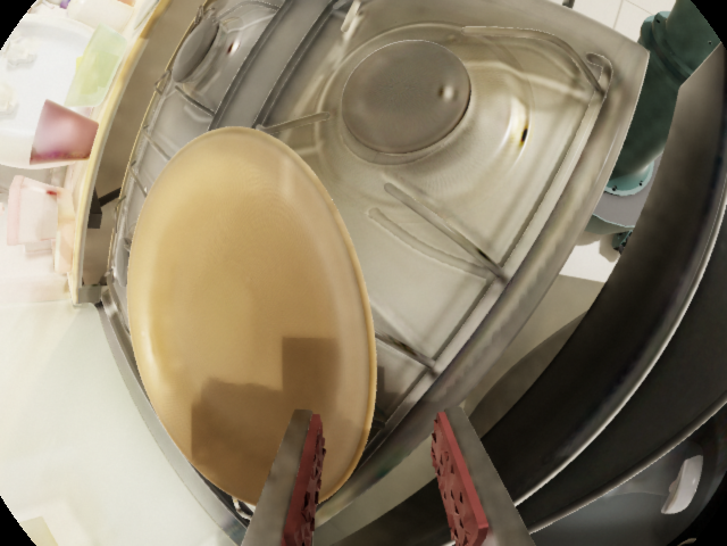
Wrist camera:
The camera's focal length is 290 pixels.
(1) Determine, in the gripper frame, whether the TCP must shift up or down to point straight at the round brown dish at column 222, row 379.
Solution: Down
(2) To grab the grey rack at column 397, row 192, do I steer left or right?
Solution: Right
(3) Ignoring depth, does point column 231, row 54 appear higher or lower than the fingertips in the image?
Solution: Higher
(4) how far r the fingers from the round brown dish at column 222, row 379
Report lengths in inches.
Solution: Roughly 5.9 inches
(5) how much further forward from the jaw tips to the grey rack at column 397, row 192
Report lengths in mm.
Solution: Roughly 60 millimetres
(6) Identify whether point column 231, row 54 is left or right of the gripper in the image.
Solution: Left
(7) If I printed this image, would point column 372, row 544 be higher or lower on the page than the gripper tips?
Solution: Lower
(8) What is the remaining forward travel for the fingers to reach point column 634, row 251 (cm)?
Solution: Roughly 1.4 centimetres
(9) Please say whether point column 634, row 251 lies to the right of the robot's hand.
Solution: Yep
